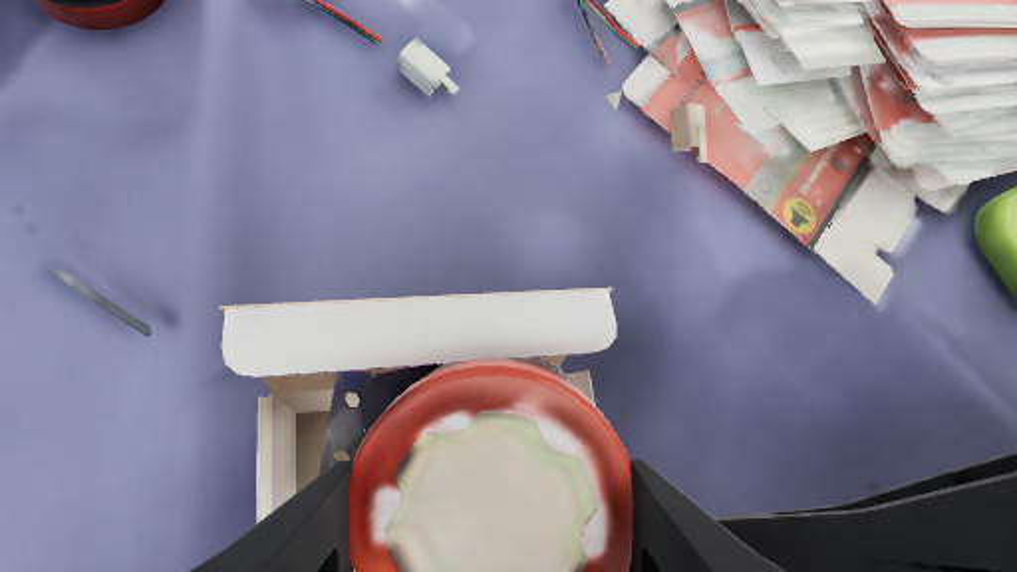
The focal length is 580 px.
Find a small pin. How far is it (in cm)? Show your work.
Location: (126, 318)
Edges: (42, 262), (151, 333)
Apparent span = √((151 − 42)² + (333 − 262)²) = 130 px
Real span ≈ 4.4 cm
Depth = focal length × real span / apparent span = 580 × 4.4 / 130 = 19.6 cm
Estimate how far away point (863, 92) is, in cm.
25.3
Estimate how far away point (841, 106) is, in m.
0.258
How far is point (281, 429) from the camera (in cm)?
16.4
